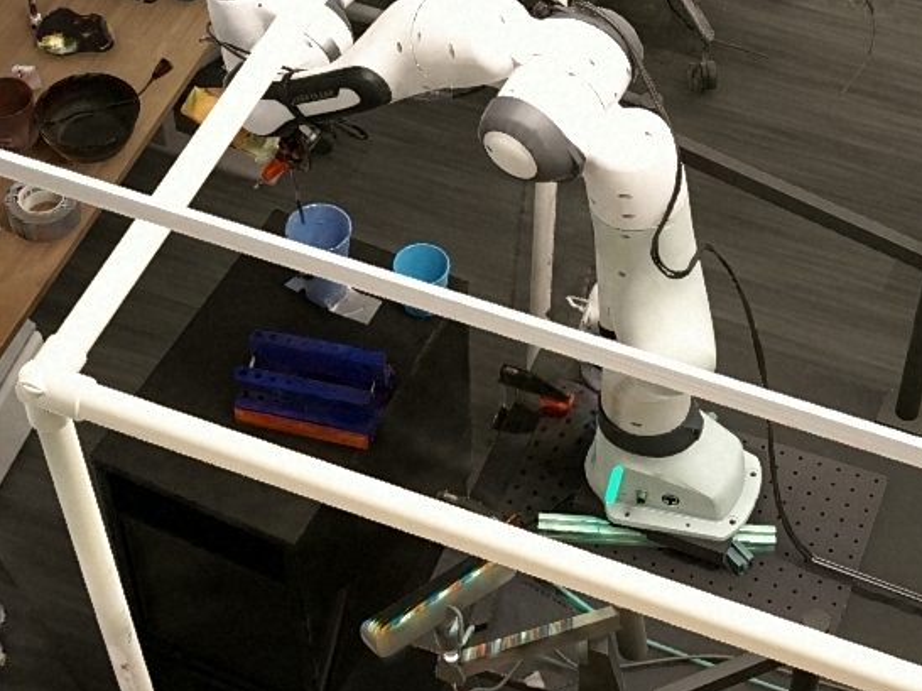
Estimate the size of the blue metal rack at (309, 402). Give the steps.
Actual span ≈ 20.8 cm
Opposite edges: (236, 371), (384, 402)
Apparent span = √((384 - 236)² + (402 - 371)²) = 151 px
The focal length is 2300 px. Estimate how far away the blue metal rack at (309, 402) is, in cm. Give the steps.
Distance from the camera = focal length · actual span / apparent span = 2300 · 20.8 / 151 = 316.8 cm
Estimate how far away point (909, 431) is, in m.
3.041
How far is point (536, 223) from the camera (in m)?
3.608
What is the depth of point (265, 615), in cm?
320.3
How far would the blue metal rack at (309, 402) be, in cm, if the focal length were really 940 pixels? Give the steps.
Distance from the camera = focal length · actual span / apparent span = 940 · 20.8 / 151 = 129.5 cm
